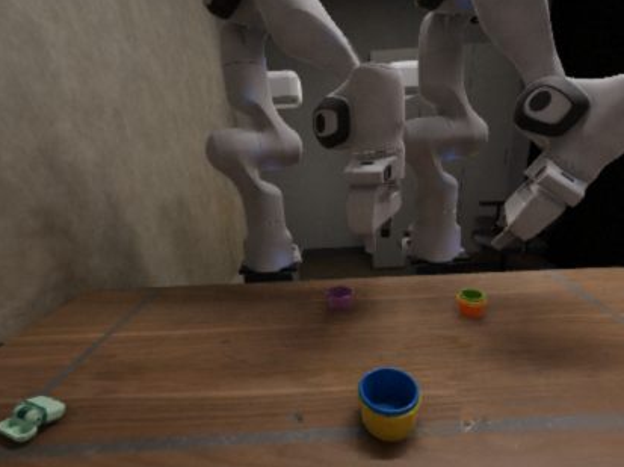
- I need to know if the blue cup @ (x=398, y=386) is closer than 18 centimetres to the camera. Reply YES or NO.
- NO
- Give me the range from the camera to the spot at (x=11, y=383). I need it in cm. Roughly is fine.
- 54 centimetres from the camera.
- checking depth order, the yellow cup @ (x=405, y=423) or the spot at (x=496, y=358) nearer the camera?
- The nearer one is the yellow cup @ (x=405, y=423).
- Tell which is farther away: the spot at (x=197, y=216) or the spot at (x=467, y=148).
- Farther: the spot at (x=197, y=216)
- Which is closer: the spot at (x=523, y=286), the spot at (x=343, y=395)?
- It's the spot at (x=343, y=395).
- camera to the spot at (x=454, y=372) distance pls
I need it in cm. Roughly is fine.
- 45 centimetres.
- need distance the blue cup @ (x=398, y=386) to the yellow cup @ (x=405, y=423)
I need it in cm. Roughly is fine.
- The distance is about 6 centimetres.
